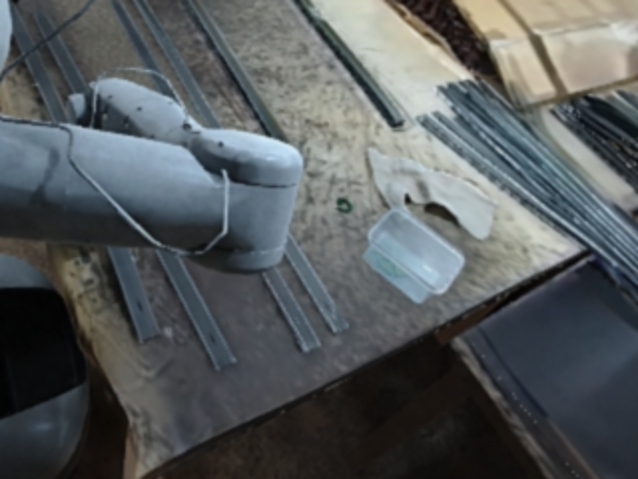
[request] Report the depth value at the spot at x=421, y=86. A rough figure will do.
[reply] Approx. 144 cm
[request] So how far is the spot at x=421, y=86 from the dark grey leather strip at x=130, y=276? A rough figure will do.
[reply] Approx. 98 cm
[request] Checking: how far is the dark grey leather strip at x=130, y=276 from my camera right now? A rough figure will do.
[reply] Approx. 83 cm
[request] Which one is more distant from the lens: the spot at x=142, y=142 or the light grey cloth at x=423, y=180?
[reply] The light grey cloth at x=423, y=180
[request] At what distance from the camera does the spot at x=331, y=12 appear? A rough figure will do.
[reply] Approx. 153 cm
[request] Pick the farther one: the spot at x=138, y=254 or the spot at x=70, y=62.
[reply] The spot at x=70, y=62
[request] How far back from the lens is the spot at x=457, y=216? A rough figure will do.
[reply] Approx. 116 cm
